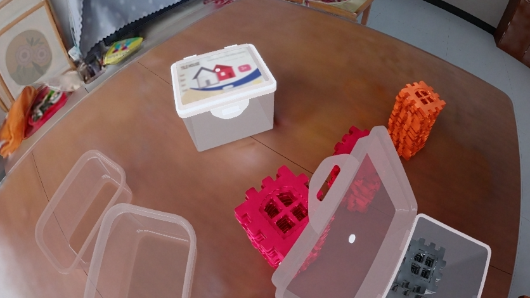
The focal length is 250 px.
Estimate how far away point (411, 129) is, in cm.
29.8
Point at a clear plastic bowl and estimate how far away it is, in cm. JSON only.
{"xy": [168, 266], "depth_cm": 21.7}
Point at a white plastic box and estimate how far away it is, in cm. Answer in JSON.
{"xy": [219, 106], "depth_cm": 27.1}
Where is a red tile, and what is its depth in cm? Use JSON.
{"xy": [258, 221], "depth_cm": 14.5}
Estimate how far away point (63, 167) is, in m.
0.278
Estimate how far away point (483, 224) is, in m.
0.251
